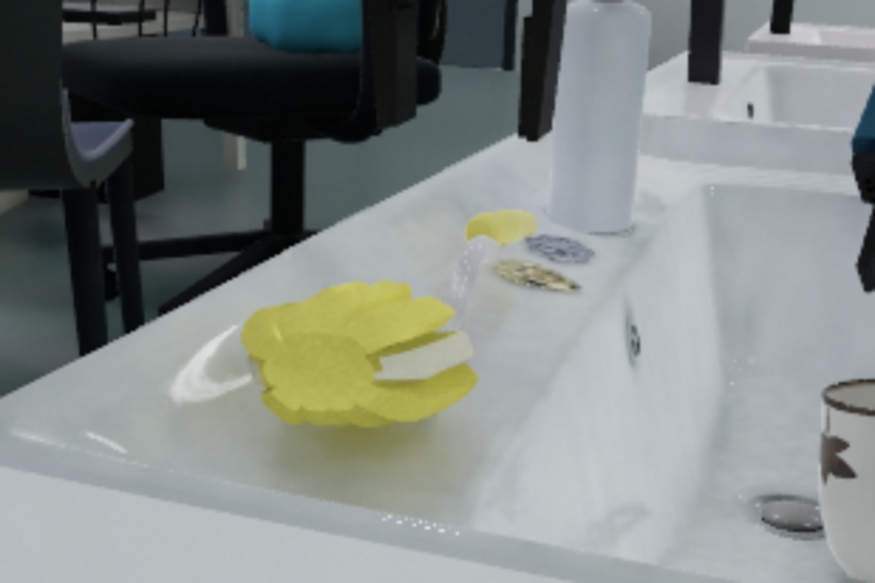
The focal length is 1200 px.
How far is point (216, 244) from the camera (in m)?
1.972
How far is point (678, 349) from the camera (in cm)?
70.7
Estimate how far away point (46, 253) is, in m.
2.307
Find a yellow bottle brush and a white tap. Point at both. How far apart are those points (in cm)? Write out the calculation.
Yellow bottle brush: at (403, 369), depth: about 32.8 cm
White tap: at (596, 77), depth: about 62.8 cm
Offset in the image plane: about 17.2 cm
Depth offset = 62.8 - 32.8 = 30.0 cm
Distance = sqrt(offset in the image plane^2 + depth offset^2) = sqrt(17.2^2 + 30.0^2) = 34.6 cm
